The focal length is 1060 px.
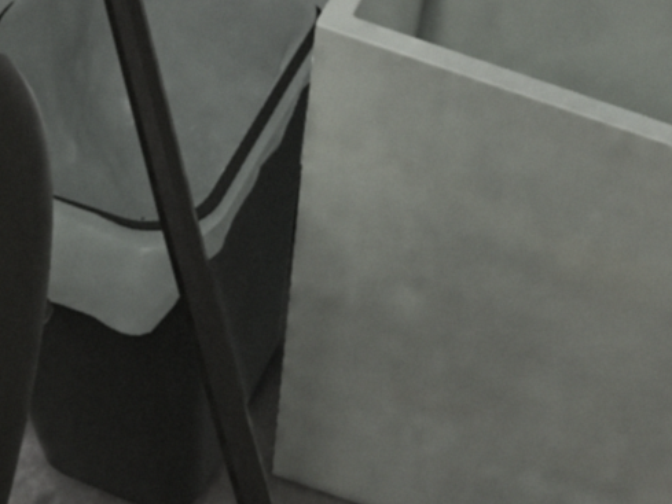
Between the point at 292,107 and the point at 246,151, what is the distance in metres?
0.07

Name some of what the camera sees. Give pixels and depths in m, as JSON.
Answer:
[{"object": "open grey box", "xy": [592, 246], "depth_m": 0.786}]

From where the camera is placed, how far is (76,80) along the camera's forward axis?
1.03 meters

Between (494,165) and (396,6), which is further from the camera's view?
(396,6)

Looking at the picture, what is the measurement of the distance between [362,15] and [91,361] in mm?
416

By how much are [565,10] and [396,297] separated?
311 millimetres

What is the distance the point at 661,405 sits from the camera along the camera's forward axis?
89.6cm

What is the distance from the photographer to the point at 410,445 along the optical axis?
1.09 metres

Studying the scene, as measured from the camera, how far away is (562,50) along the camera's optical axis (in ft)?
3.32

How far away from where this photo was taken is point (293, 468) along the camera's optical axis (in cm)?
121.9

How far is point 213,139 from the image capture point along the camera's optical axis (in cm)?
104.5

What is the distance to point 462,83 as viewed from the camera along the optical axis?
720 mm

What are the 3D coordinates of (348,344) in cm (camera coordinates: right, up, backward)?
(1.2, -8.7, -99.3)

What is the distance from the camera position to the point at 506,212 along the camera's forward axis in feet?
2.60

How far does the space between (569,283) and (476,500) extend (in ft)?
1.29

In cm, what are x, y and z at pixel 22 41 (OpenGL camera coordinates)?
(-26.1, 17.4, -95.1)
